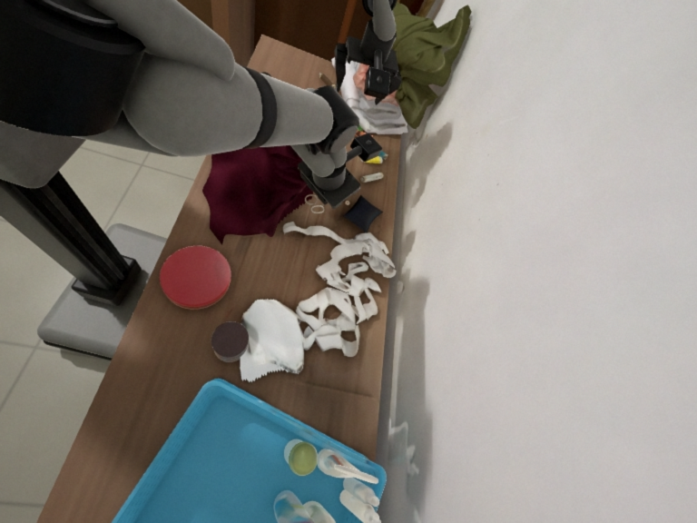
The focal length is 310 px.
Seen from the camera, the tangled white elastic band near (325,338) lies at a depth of 22.0 inches.
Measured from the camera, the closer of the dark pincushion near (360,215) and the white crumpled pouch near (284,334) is the white crumpled pouch.
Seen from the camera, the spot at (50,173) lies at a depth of 19.0 inches.
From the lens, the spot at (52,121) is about 6.5 inches away.
